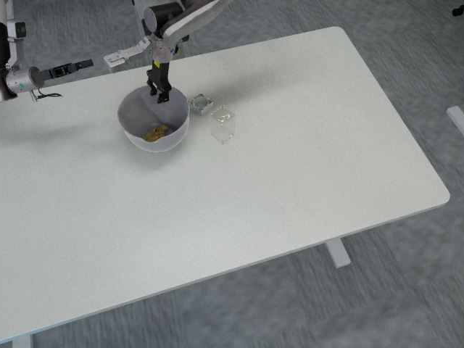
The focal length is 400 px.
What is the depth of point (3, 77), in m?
1.086
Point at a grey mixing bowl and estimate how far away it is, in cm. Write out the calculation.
Position in the image: (148, 112)
Opposite edges: (117, 116), (189, 120)
Apparent size = √((189 − 117)² + (120 − 116)²) = 72 px
Real size ≈ 20.9 cm
Distance from the camera = focal length × real size / apparent size = 400 × 20.9 / 72 = 116.1 cm
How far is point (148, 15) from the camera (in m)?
0.964
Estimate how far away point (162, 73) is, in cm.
110.2
